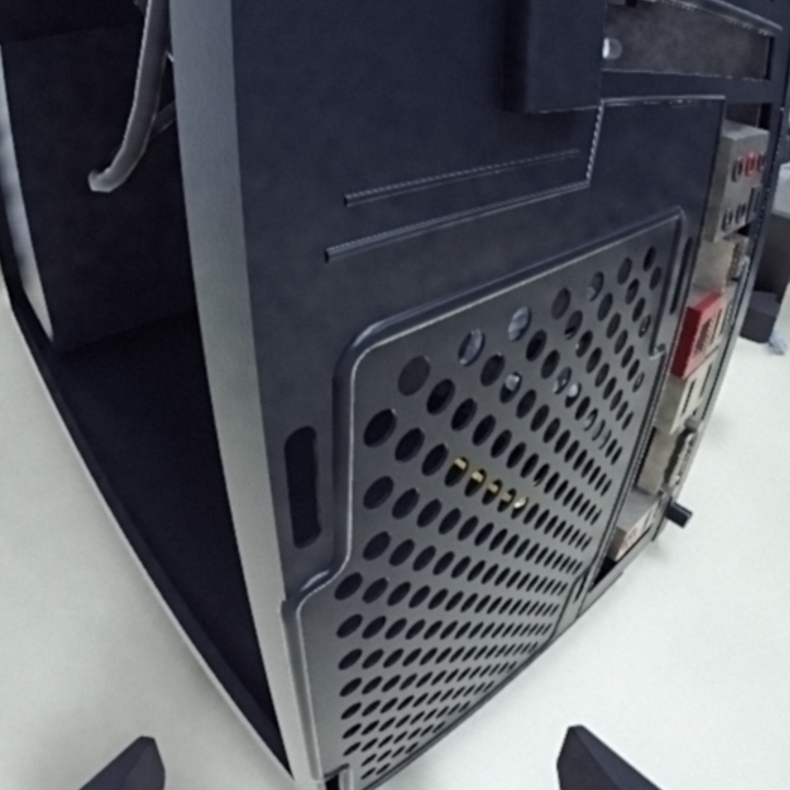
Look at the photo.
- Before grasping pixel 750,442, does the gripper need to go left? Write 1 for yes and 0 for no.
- 0
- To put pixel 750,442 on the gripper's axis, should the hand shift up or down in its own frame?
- down
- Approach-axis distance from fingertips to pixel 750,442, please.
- 19.1 cm
